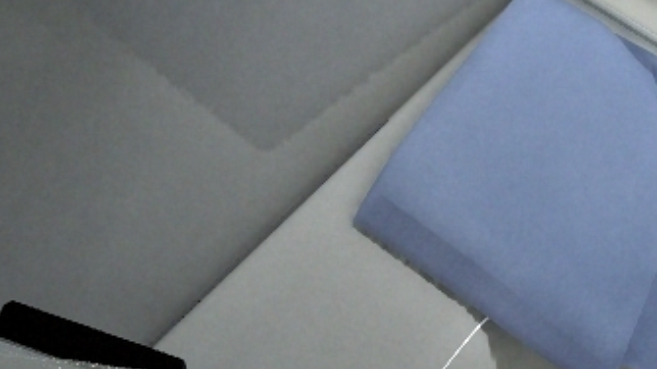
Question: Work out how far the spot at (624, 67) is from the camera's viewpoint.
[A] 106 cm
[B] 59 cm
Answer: [A]

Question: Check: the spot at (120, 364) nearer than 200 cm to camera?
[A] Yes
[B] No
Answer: [A]

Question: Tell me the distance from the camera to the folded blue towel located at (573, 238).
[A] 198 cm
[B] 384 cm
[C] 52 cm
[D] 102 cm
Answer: [D]

